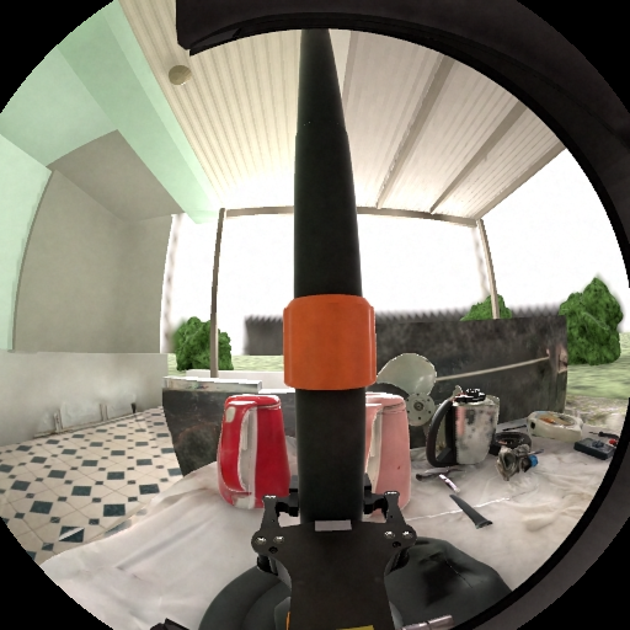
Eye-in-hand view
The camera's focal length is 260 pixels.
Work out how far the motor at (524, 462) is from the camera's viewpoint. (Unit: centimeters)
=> 41.2
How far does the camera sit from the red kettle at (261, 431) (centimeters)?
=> 47.0
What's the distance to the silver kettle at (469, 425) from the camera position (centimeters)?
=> 53.1
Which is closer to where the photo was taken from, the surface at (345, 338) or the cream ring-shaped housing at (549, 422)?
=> surface at (345, 338)
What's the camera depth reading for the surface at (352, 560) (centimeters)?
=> 8.5
